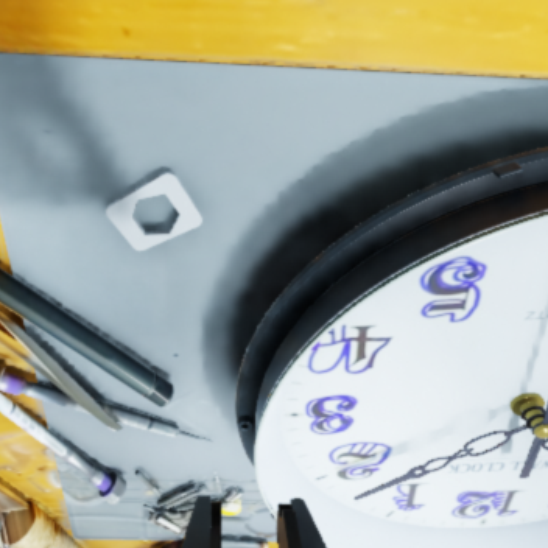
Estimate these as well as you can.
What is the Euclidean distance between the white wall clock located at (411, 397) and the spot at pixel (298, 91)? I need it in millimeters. Roughly 112 mm.
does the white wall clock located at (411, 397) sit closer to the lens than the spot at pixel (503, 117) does No.
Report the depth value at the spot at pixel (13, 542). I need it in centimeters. Roughly 27.5 cm.
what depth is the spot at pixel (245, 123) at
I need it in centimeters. Roughly 13.8 cm.
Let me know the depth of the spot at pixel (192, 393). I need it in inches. Roughly 9.1 in.
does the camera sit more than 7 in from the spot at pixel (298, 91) No.
